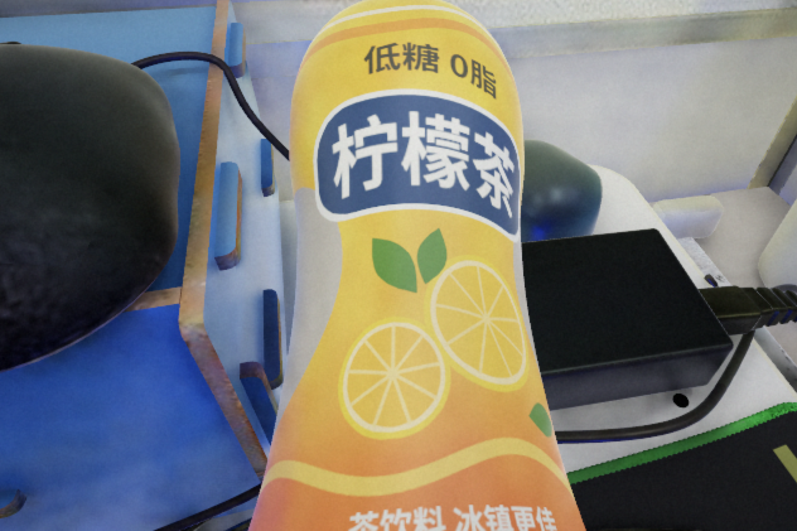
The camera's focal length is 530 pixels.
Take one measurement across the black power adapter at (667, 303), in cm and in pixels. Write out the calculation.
True span ≈ 8.0 cm
Edges: (655, 228), (682, 389)
Apparent span = sqrt((682 - 655)^2 + (389 - 228)^2) = 163 px
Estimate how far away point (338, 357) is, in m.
0.10
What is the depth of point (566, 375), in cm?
21.1
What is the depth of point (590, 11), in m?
0.32
